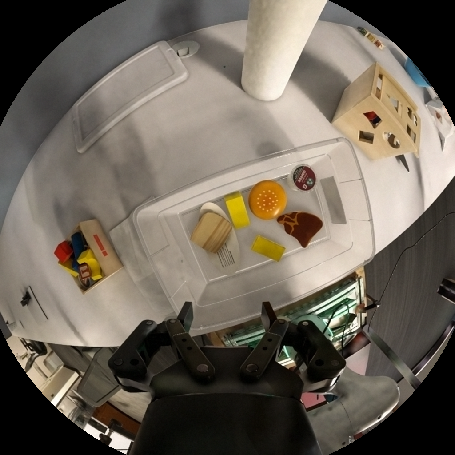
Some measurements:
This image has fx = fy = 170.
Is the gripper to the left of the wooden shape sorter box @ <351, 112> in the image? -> yes
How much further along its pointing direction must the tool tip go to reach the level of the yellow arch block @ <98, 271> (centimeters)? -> roughly 11.1 centimeters
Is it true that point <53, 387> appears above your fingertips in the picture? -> no
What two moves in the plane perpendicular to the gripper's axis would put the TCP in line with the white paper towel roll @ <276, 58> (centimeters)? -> right 7.0 centimeters / up 32.5 centimeters
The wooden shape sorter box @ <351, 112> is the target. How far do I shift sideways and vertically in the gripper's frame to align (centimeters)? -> right 23.0 centimeters / up 29.4 centimeters
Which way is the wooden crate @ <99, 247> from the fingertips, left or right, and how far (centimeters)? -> left 27.4 centimeters
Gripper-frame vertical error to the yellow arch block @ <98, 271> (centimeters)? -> down 1.8 centimeters
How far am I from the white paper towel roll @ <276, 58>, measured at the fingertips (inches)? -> roughly 13.1 inches
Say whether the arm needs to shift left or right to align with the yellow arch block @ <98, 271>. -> left
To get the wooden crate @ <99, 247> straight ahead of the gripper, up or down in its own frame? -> up
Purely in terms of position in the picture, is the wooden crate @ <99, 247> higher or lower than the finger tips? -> higher
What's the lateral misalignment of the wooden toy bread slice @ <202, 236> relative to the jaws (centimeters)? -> left 4.5 centimeters
